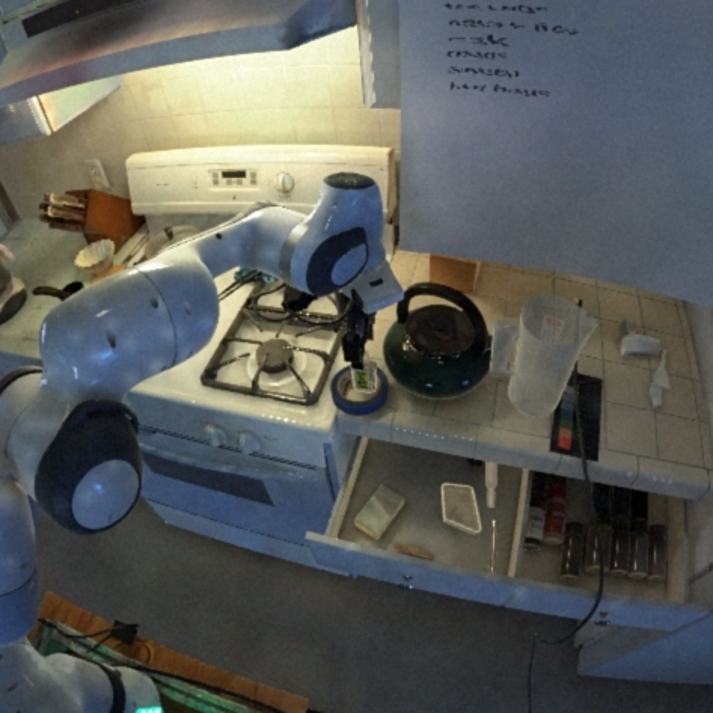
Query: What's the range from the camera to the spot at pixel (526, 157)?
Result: 74.3 cm
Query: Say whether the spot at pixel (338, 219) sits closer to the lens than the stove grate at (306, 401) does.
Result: yes
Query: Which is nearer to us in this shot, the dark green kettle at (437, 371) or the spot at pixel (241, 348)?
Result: the dark green kettle at (437, 371)
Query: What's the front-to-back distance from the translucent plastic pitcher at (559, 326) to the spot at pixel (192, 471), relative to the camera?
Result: 37.7 cm
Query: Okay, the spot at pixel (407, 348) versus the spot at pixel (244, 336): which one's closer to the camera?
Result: the spot at pixel (407, 348)
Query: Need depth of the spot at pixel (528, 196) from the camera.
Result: 79.3 cm
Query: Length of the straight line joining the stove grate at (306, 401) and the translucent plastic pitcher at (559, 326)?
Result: 49.1 cm
